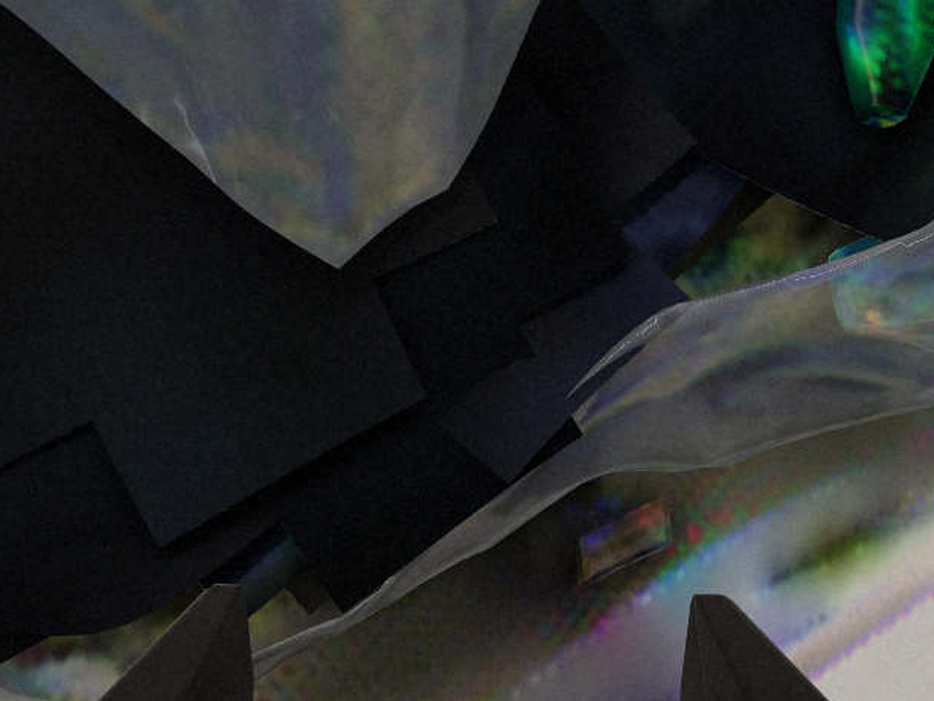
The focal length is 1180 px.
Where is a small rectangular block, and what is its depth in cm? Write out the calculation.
Location: (616, 537)
Edge pixels: (577, 564), (670, 518)
Span in pixels = sqrt((670 - 577)^2 + (564 - 518)^2) = 104 px
Actual span ≈ 1.9 cm
Distance = focal length * actual span / span in pixels = 1180 * 1.9 / 104 = 21.6 cm
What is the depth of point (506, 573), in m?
0.21
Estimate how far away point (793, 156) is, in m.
0.22
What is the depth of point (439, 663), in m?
0.21
